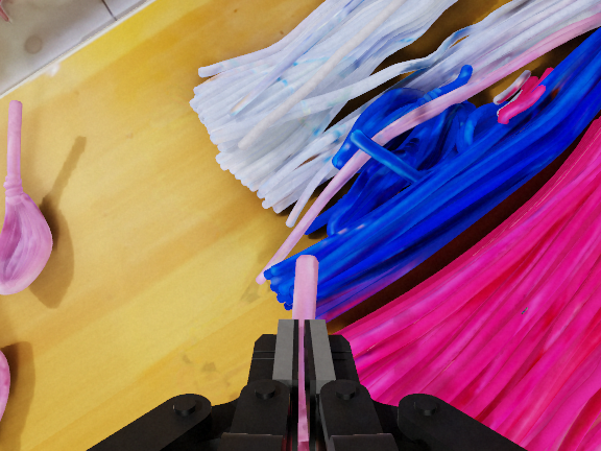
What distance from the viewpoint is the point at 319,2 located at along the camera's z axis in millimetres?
354

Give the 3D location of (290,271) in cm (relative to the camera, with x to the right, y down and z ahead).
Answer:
(-0.5, 2.5, 26.4)

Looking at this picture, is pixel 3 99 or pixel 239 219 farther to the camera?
pixel 3 99

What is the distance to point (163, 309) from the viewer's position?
12.80 inches

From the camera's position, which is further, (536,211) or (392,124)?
(392,124)

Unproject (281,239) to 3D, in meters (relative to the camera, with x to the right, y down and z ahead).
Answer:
(-0.013, 0.009, 0.329)

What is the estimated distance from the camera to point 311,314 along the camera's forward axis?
0.557ft

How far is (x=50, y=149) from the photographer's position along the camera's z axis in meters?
0.346

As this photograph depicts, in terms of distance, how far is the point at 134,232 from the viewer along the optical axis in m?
0.334

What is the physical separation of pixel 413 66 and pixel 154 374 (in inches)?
10.21

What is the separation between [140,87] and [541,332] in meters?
0.294

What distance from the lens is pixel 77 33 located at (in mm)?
876

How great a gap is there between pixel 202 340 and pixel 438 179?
0.178 metres

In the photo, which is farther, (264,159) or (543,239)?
(264,159)

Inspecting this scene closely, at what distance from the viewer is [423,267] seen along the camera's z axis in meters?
0.322

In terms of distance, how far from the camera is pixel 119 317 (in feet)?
1.068

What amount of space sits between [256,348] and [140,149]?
0.770 feet

